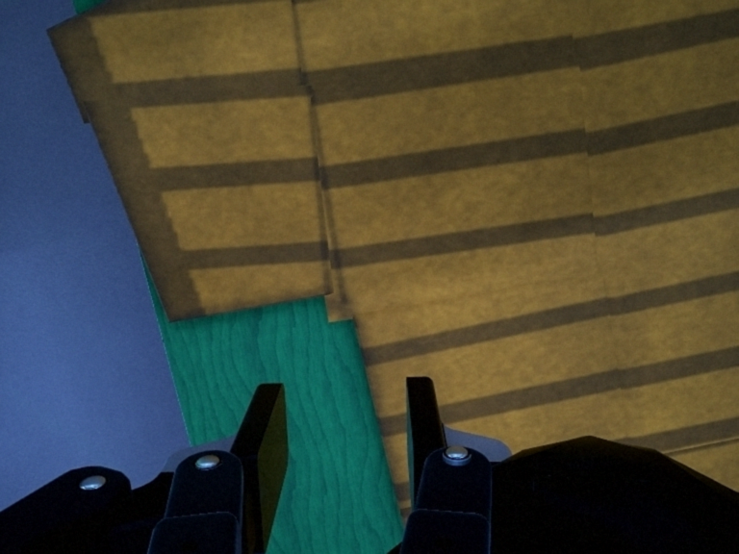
How distant is the surface at (679, 388) from the surface at (40, 277)?
26.3 cm.

How distant is the surface at (606, 202) from the surface at (65, 62)?
17.1 cm.

How distant is the surface at (296, 125) from the surface at (235, 165)?
2.3 cm.

